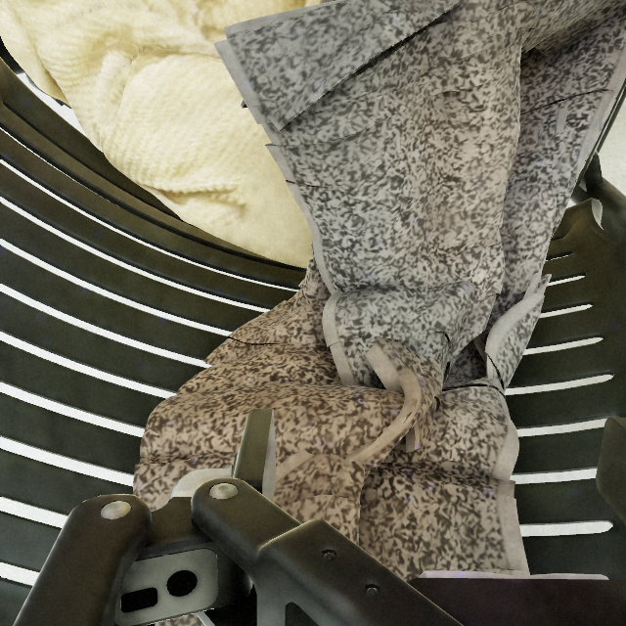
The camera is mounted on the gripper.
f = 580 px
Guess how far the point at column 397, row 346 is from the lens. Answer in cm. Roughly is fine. 28 cm
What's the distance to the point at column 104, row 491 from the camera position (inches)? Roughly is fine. 12 in
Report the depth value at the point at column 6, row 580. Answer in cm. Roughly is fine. 27 cm
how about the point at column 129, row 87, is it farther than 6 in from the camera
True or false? true
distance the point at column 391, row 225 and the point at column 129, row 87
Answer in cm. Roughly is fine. 18 cm
